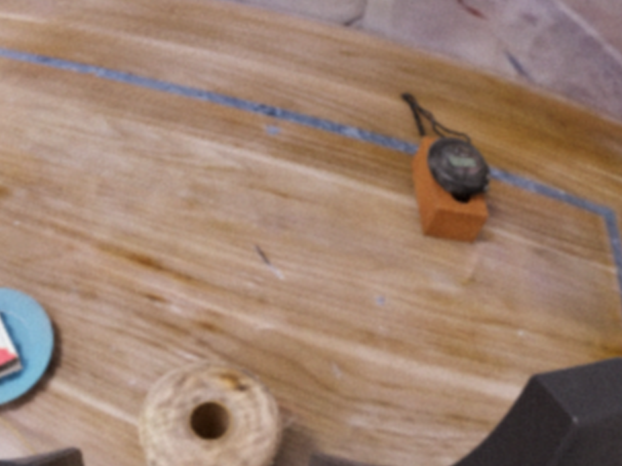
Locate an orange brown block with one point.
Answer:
[444,212]

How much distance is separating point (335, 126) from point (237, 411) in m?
0.383

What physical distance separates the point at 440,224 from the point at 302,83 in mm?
258

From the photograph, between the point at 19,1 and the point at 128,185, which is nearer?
the point at 128,185

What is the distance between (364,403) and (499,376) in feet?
0.393

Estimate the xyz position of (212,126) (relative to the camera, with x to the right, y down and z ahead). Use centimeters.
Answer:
(-10.3, -11.3, 50.5)

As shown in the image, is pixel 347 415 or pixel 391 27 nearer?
pixel 347 415

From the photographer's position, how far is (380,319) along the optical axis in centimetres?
39.2

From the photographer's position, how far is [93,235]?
1.277ft

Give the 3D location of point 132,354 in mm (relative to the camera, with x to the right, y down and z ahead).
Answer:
(-125, 89, 332)

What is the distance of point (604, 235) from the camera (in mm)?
510

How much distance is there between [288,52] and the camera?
24.80 inches

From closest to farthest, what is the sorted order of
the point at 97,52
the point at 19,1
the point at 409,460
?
the point at 409,460 < the point at 97,52 < the point at 19,1

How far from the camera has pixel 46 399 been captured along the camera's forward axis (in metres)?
0.294

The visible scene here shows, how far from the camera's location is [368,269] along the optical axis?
42.1 cm

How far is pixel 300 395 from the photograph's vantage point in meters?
0.339

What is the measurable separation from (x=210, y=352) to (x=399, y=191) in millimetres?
249

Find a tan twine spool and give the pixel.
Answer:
[218,434]

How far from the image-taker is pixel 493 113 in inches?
24.46
